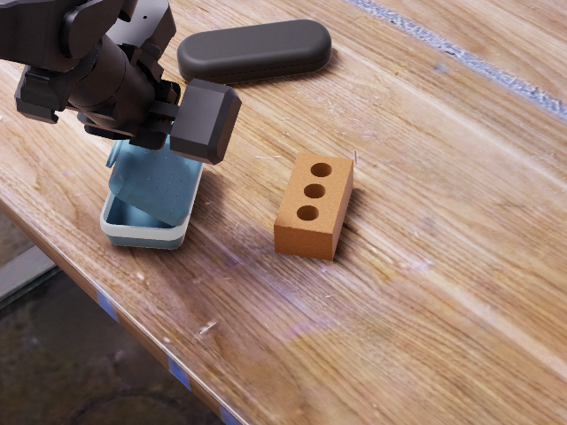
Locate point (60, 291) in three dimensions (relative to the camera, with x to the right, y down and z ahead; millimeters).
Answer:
(-414, 148, 2193)

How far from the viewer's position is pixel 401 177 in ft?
3.650

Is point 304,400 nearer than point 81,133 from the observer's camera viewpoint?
Yes

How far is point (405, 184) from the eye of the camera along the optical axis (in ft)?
3.627

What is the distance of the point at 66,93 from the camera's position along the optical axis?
838 millimetres

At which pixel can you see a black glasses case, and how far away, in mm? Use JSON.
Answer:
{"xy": [271, 46], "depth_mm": 1209}

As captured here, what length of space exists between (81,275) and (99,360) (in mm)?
1065

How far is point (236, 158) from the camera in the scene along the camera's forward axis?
113.8cm

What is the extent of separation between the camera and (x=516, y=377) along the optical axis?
0.941m

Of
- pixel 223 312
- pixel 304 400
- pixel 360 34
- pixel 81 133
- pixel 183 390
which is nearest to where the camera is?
pixel 304 400

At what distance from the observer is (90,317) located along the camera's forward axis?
214.6 cm

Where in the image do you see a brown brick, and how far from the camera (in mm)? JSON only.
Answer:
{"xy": [312, 176], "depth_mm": 1065}

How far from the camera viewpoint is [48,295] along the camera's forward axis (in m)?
2.188

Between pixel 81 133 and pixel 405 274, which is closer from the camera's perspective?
pixel 405 274

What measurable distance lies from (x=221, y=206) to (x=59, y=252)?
0.153m

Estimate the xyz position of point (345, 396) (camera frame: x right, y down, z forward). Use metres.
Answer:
(0.048, 0.145, 0.931)

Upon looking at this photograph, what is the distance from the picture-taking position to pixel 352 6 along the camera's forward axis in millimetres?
1316

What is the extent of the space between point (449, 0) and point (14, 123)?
497 mm

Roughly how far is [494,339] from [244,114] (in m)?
0.363
